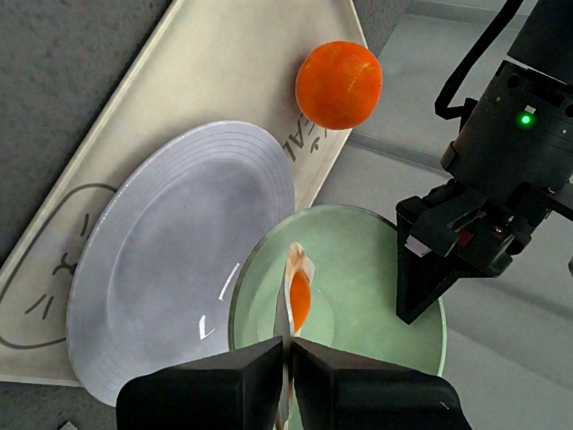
What's the distance from my viewpoint to the orange at <344, 80>? [inches] Number only.
15.3
Estimate the camera's range to the spot at <78, 113>. [inches] Number only.
10.8
does the spot at <121, 1> sit further than 6.1 inches away from the lens
Yes or no?
Yes
